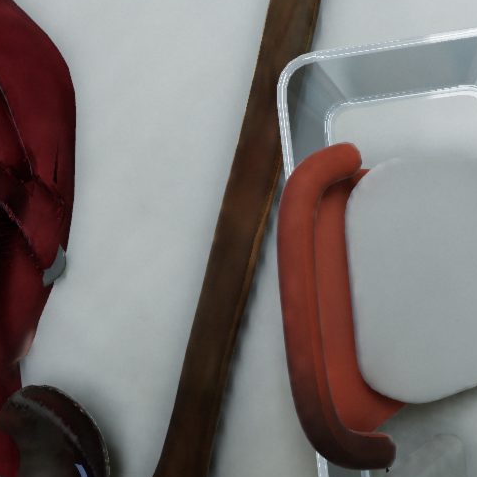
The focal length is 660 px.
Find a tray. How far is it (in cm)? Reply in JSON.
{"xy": [304, 120], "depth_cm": 17.9}
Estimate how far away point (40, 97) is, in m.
0.214
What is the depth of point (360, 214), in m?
0.174
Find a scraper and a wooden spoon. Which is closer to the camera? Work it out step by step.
Scraper: pixel (420, 349), depth ≈ 18.2 cm
Wooden spoon: pixel (257, 162), depth ≈ 20.4 cm
Depths: 18.2 < 20.4
Closer to the camera: scraper
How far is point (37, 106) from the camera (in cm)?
21.4
